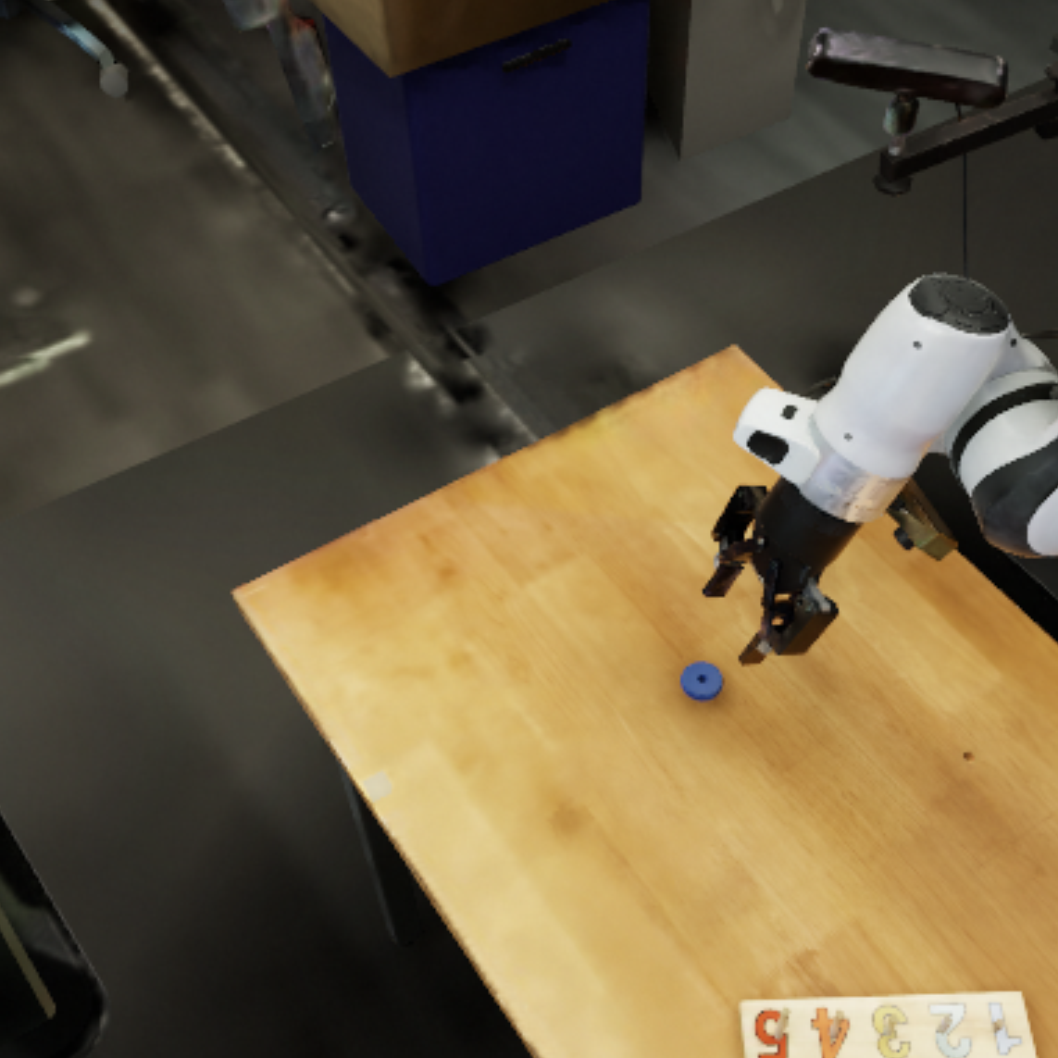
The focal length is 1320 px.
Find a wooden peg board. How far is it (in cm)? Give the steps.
Location: (984, 1045)
Endpoints: (741, 1040), (1029, 1029)
Size in pixels = sqrt((1029 - 741)^2 + (1040 - 1029)^2) = 288 px
Actual size: about 21.6 cm
Distance from the camera = focal length * actual size / size in pixels = 1320 * 21.6 / 288 = 99.0 cm
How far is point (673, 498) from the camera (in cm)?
131.0
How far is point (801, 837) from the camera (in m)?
1.09
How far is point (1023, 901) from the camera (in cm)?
106.2
